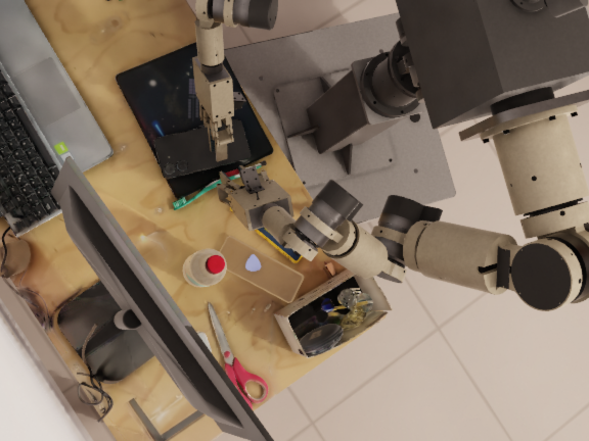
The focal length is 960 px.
Question: the depth at the laptop at pixel column 42, row 67? Reply in plain English.
Answer: The laptop at pixel column 42, row 67 is at a depth of 1.75 metres.

Question: distance camera the cardboard box at pixel column 280, row 316
Reply in plain English.
Answer: The z-distance from the camera to the cardboard box at pixel column 280, row 316 is 1.78 metres.

Question: Is the clear case lid at pixel column 268, row 281 out past 4.2 metres from the camera? Yes or no?
Answer: No.

Question: Give me the direct distance from the clear case lid at pixel column 268, row 281 to the laptop at pixel column 42, row 67. Reply in plain English.
Answer: A straight line from the clear case lid at pixel column 268, row 281 to the laptop at pixel column 42, row 67 would be 0.58 metres long.

Question: how far away is the black monitor at pixel column 120, row 345 from the camera in this shot
Reply in plain English.
Answer: In camera coordinates, the black monitor at pixel column 120, row 345 has a depth of 1.72 metres.

Question: distance from point column 437, row 229 to point column 81, row 271? Reply in plain English.
Answer: Point column 81, row 271 lies at a distance from point column 437, row 229 of about 0.65 metres.

Question: How much farther from the viewer is point column 476, row 170 than point column 291, row 50? Reply in plain English.
Answer: The camera's distance to point column 476, row 170 is greater than its distance to point column 291, row 50 by 0.42 metres.

Question: What's the depth to point column 437, row 229? Reply in plain English.
Answer: The camera is separated from point column 437, row 229 by 1.57 metres.

